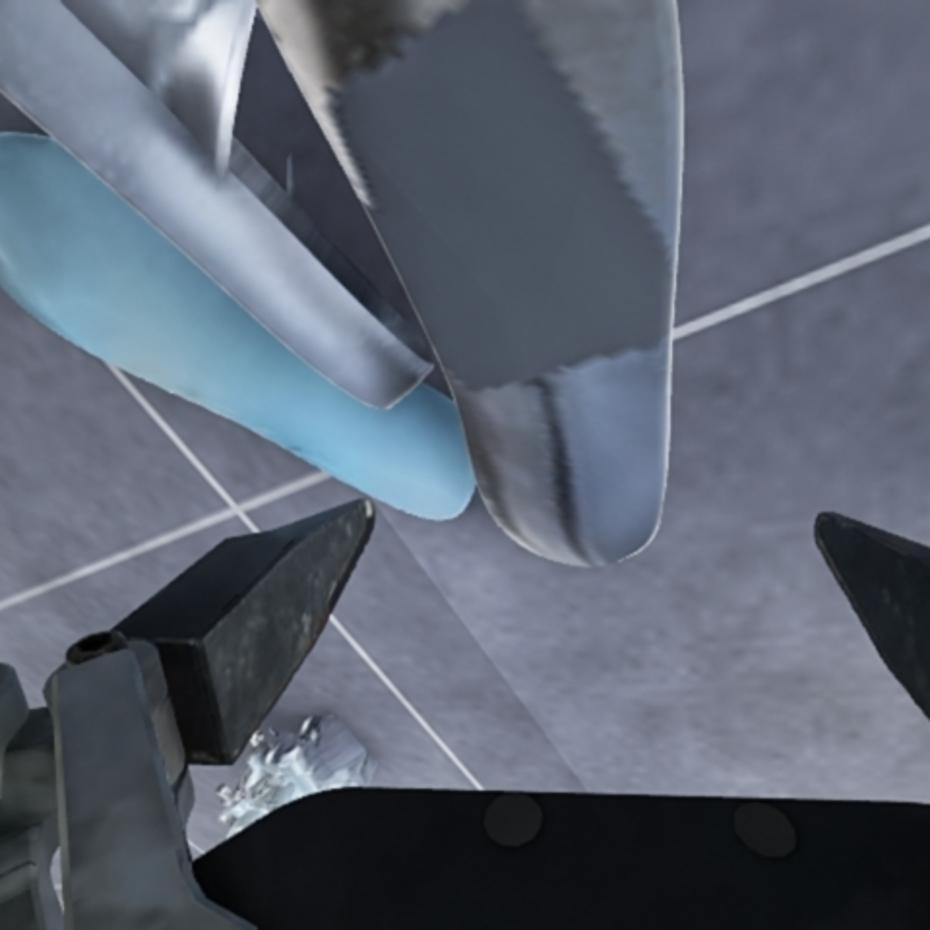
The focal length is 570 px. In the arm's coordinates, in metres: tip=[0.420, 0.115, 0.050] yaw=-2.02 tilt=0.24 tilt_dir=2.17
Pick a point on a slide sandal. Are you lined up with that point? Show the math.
Slide sandal: pixel (504, 206)
Where the gripper would land: (612, 380)
Gap right in the image ~ -0.032 m
Gap up in the image ~ 0.057 m
Image right, in the arm's axes = (cos(yaw), sin(yaw)) = (cos(-2.02), sin(-2.02)) = (-0.434, -0.901)
Image up, in the arm's axes = (-sin(yaw), cos(yaw)) = (0.901, -0.434)
Move = gap right * image right + gap up * image up = -0.032 * (-0.434, -0.901) + 0.057 * (0.901, -0.434) = (0.065, 0.004) m
New position = tip + move = (0.420, 0.115) + (0.065, 0.004) = (0.485, 0.119) m
Distance to move = sqrt(0.065**2 + 0.004**2) = 0.065 m
Lined up (within 0.02 m)? 0.065 >= 0.02, so no
